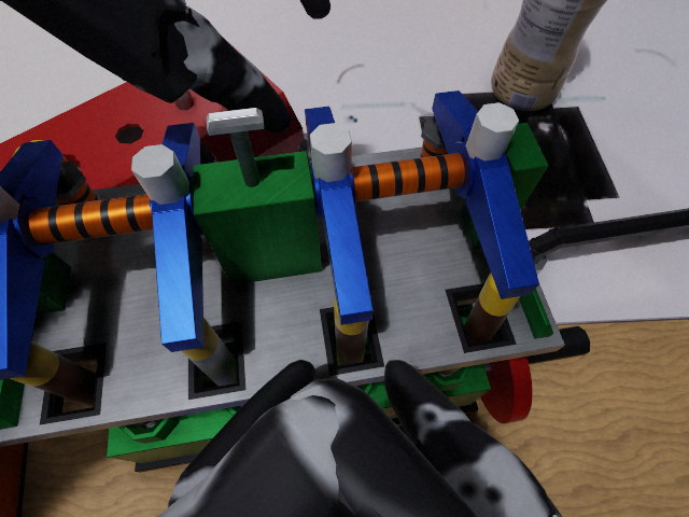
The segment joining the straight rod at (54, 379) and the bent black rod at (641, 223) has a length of 341 millimeters.
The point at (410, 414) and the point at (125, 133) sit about 340 millimeters from each other.
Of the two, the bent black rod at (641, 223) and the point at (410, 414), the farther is the bent black rod at (641, 223).
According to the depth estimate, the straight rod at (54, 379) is 147 millimeters from the camera.
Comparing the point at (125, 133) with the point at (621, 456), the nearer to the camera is the point at (621, 456).
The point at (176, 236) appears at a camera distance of 134 millimeters.
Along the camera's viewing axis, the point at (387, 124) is 408 millimeters out.
